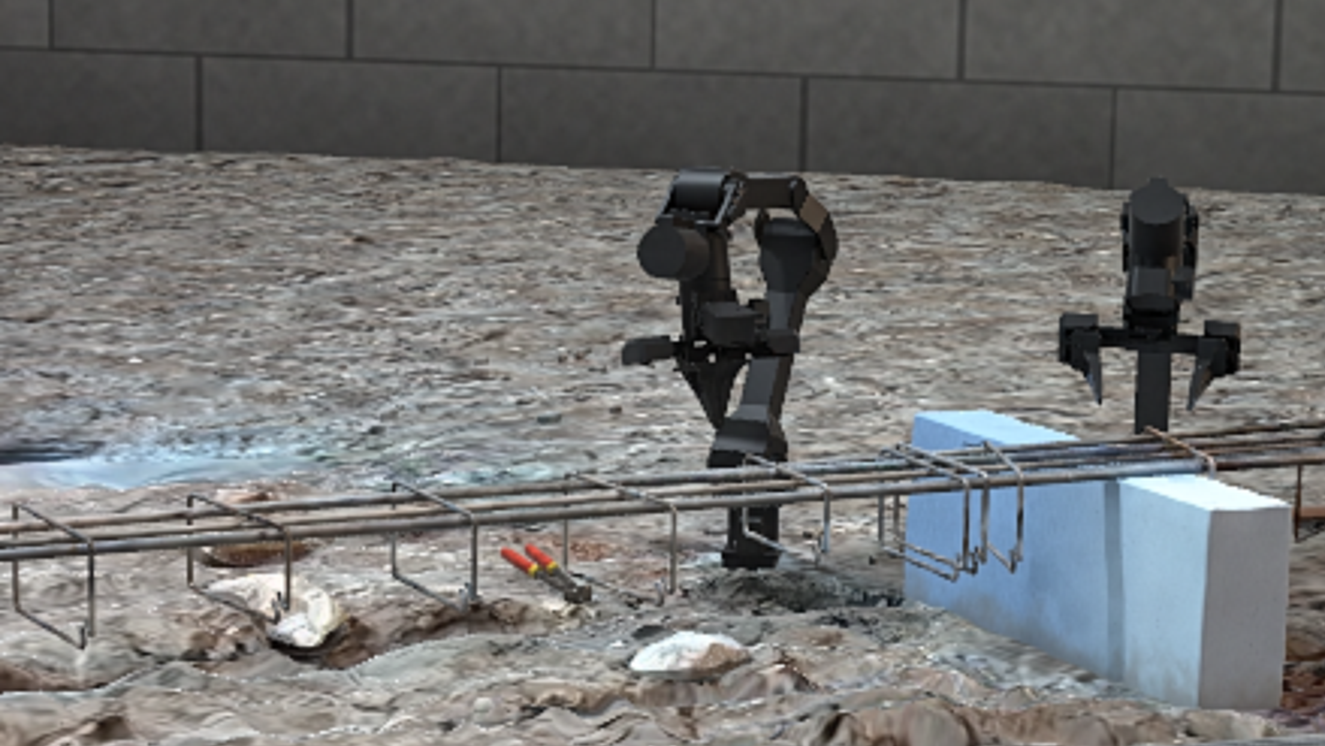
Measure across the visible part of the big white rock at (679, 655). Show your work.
Real span ≈ 11.7 cm
Edge pixels: (637, 655), (753, 655)
Span in the image = 753 - 637 = 116 px
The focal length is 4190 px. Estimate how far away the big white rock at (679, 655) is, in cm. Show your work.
Depth = focal length * real span / span in the image = 4190 * 11.7 / 116 = 422.6 cm
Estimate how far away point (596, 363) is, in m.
6.131
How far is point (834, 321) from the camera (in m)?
6.423
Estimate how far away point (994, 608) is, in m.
4.450
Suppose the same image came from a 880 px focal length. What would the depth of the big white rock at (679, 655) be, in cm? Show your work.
Depth = focal length * real span / span in the image = 880 * 11.7 / 116 = 88.8 cm
